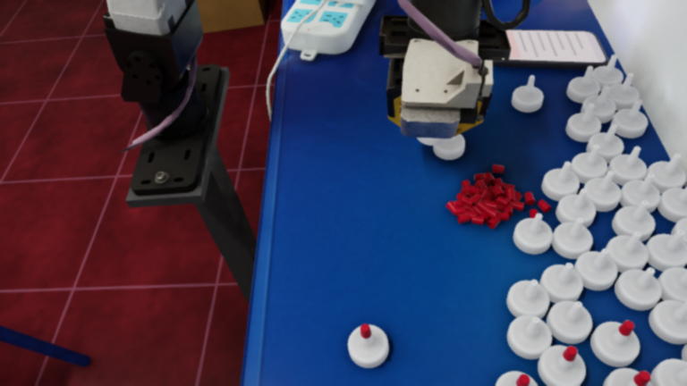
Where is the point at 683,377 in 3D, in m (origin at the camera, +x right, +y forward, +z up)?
(0.235, 0.359, -0.127)

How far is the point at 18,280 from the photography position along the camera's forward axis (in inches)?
57.05

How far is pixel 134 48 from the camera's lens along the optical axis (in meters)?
0.476

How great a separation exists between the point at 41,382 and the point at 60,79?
1.236 meters

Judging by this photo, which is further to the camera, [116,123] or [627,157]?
[116,123]

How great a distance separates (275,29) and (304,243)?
174.7cm

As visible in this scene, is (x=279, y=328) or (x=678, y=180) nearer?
(x=279, y=328)

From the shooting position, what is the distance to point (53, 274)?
1448 mm

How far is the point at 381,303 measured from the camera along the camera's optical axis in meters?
0.442

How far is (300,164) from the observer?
1.810 ft

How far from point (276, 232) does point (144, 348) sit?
0.954 m

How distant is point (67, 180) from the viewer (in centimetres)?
167.3

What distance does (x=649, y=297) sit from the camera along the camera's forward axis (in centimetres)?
40.8

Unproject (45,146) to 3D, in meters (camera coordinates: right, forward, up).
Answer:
(-1.022, 1.785, 0.158)

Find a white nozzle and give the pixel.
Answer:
[537,239]

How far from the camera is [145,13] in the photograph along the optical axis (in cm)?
44.9

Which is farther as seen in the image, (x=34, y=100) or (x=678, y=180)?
(x=34, y=100)

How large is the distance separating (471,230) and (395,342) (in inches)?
5.05
